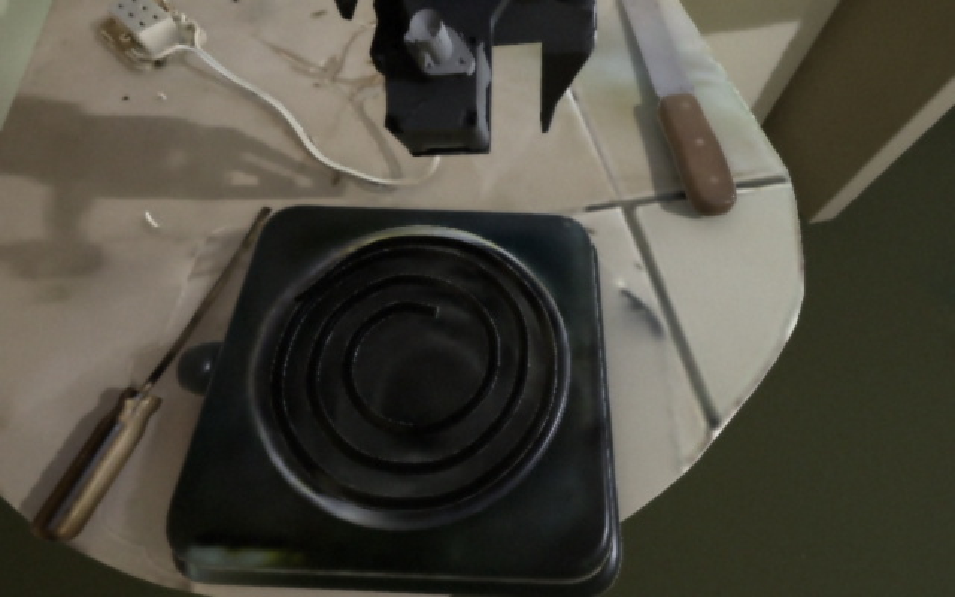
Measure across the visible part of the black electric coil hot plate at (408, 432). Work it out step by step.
Physical size ≈ 22.9 cm
Edges: (189, 393), (609, 408)
Size in pixels = √((609 - 189)² + (408 - 393)²) = 420 px
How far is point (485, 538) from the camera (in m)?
0.210
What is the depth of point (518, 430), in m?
0.231
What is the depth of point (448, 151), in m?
0.141
